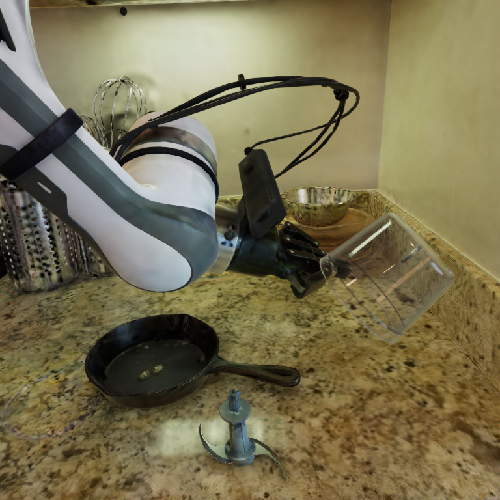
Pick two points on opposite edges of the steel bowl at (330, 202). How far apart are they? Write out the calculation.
True size ~ 10.9 cm
Endpoints: (287, 207), (348, 207)
Apparent size = 348 - 287 = 61 px
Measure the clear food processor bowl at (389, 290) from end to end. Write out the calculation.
True size ~ 11.8 cm
Endpoints: (349, 238), (424, 313)
Apparent size = sqrt((424 - 349)**2 + (313 - 238)**2) = 106 px
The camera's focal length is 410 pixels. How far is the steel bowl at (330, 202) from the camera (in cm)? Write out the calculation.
Distance from the camera = focal length * true size / apparent size = 410 * 10.9 / 61 = 73.3 cm
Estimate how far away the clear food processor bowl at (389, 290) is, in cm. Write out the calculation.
Distance from the camera = focal length * true size / apparent size = 410 * 11.8 / 106 = 45.6 cm
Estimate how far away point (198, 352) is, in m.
0.524
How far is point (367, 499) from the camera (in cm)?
33.4
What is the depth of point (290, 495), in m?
0.340
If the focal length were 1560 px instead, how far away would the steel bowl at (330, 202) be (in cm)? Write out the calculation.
Distance from the camera = focal length * true size / apparent size = 1560 * 10.9 / 61 = 278.8 cm
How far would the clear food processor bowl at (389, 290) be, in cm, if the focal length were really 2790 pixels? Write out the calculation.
Distance from the camera = focal length * true size / apparent size = 2790 * 11.8 / 106 = 310.6 cm
